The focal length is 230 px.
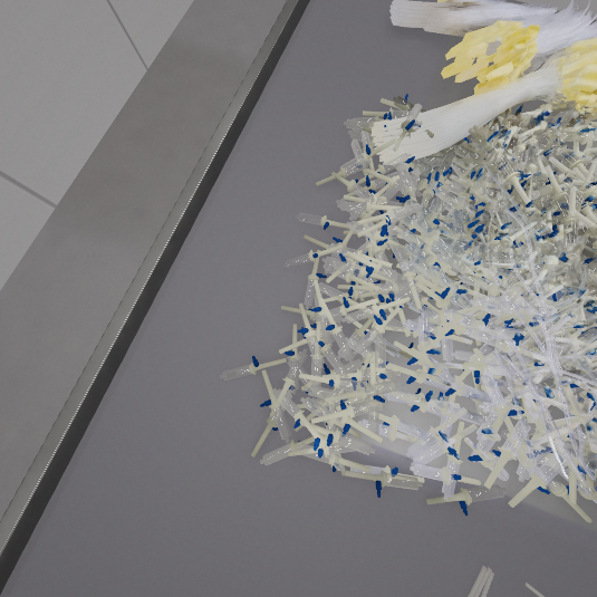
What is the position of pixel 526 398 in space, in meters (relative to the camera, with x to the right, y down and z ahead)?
(0.292, 0.130, 0.264)

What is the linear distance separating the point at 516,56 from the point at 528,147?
0.479 feet

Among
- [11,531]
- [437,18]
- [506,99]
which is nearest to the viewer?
[11,531]

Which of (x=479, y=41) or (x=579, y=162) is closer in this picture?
(x=579, y=162)

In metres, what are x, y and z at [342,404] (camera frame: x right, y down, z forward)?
(0.059, 0.142, 0.291)

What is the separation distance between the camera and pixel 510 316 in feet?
0.907

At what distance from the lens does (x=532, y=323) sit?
0.266 meters

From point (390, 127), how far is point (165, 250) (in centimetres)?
42.5

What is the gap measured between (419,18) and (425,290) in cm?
60.2

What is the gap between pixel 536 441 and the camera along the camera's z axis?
260mm

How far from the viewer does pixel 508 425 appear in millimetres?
263

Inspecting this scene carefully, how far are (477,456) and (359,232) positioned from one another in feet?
1.142

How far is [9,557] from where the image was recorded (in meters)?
0.298

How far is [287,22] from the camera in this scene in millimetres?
515

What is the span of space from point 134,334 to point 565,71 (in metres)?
0.875

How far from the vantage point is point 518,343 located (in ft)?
0.865

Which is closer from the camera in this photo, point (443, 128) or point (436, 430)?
point (436, 430)

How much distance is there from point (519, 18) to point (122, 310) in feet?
3.018

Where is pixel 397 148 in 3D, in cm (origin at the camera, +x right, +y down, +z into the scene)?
(17.1, -24.7, 40.0)

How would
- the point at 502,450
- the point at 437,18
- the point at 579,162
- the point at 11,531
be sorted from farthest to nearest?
the point at 437,18 > the point at 579,162 > the point at 11,531 > the point at 502,450

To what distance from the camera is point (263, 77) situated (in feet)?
1.628

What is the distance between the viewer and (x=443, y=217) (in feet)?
1.252

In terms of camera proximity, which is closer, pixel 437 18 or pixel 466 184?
pixel 466 184
